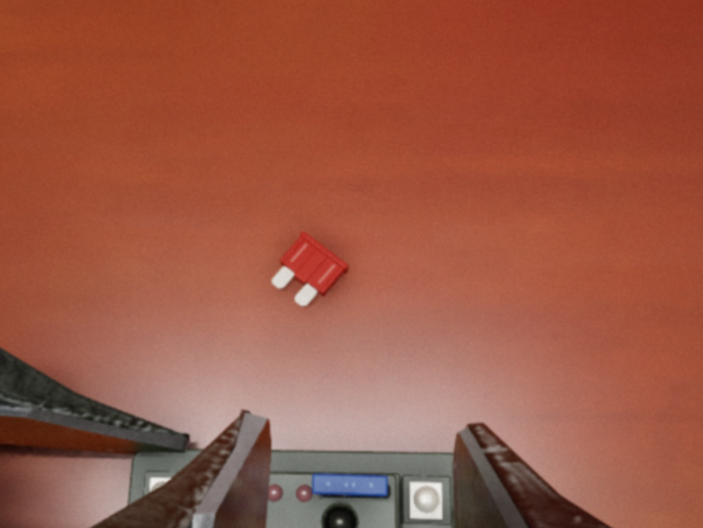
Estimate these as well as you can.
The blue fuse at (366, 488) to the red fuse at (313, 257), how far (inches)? 3.3 inches
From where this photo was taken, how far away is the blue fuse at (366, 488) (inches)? 8.4 inches
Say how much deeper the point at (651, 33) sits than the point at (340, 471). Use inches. 2.4 inches
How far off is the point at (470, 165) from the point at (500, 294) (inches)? 1.8 inches
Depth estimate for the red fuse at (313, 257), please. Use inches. 10.6 inches
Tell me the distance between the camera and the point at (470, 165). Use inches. 11.2 inches
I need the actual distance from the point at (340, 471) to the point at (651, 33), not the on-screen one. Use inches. 7.4 inches
